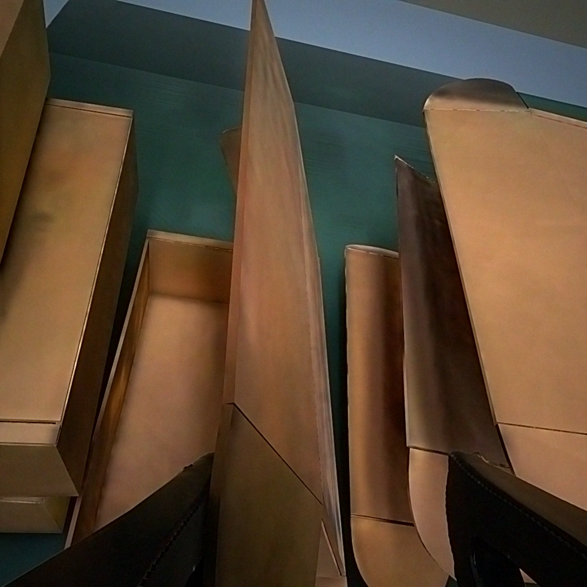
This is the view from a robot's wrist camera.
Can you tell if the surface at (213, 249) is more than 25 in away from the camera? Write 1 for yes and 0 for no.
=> 0
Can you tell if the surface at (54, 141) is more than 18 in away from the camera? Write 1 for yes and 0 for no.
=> 0
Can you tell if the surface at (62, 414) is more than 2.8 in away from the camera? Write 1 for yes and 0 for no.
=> 1
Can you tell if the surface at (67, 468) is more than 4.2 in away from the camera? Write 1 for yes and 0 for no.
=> 1
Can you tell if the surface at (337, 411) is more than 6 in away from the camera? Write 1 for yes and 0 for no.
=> 1
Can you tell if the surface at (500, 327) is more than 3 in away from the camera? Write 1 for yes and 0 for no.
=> 1
